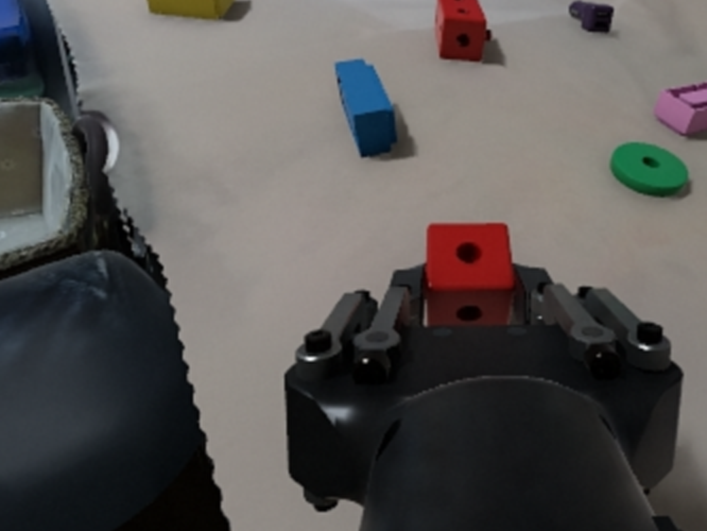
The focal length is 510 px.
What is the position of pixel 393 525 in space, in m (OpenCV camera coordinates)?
(0.007, 0.034, 0.073)

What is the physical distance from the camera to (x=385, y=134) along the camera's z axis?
30.6 cm

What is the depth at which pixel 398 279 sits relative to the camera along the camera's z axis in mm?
191

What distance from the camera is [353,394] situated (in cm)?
11.6

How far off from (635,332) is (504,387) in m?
0.050

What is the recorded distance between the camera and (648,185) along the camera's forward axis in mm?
267

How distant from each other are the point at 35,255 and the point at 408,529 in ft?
1.065

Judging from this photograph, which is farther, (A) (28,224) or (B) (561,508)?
(A) (28,224)

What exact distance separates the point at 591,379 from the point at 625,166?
0.218 meters

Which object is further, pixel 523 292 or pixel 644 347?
pixel 523 292

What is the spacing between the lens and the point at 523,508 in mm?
63

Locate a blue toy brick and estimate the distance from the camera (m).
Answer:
(366,126), 0.299 m

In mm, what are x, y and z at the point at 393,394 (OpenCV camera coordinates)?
(11, 26, 114)

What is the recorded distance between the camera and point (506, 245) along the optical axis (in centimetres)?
20.3

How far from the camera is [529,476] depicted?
0.068 m

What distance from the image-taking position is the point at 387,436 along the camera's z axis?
101 millimetres

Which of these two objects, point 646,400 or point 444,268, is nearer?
point 646,400
